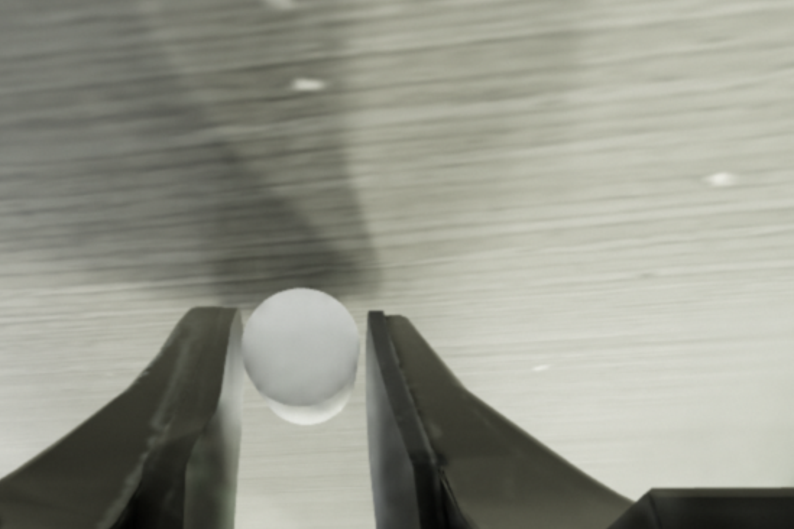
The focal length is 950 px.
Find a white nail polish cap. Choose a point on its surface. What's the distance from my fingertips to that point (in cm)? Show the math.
Where the fingertips would meet: pixel (302, 294), depth ≈ 13.8 cm
White nail polish cap: pixel (288, 369), depth ≈ 12.5 cm
Forward = object depth - fingertip depth = 12.5 - 13.8 = -1.3 cm
Right of the fingertips ≈ -0.1 cm
Down from the fingertips ≈ 0.8 cm
Straight-line distance = √(forward² + right² + down²) = √((-1.3)² + (-0.1)² + 0.8²) = 1.5 cm
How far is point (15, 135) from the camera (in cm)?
11.2
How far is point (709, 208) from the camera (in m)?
0.128
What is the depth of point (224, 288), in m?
0.151
